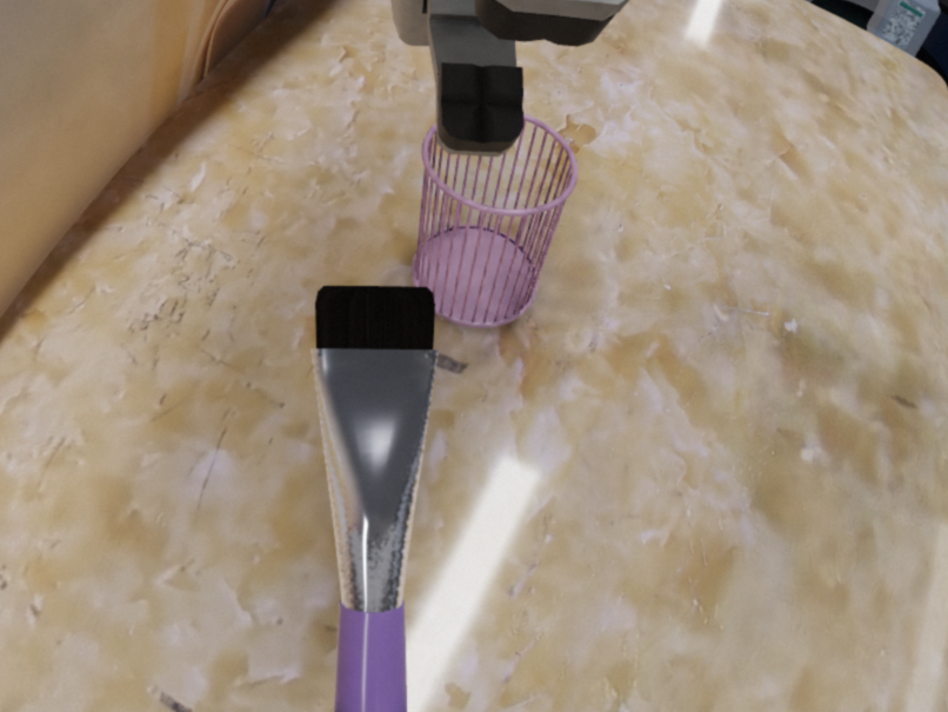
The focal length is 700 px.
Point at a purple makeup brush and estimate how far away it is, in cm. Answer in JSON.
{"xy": [360, 346], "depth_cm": 11.6}
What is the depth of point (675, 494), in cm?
35.3
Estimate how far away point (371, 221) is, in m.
0.432
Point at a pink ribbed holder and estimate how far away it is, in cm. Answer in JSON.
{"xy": [452, 261], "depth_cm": 41.5}
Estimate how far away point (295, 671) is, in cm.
31.2
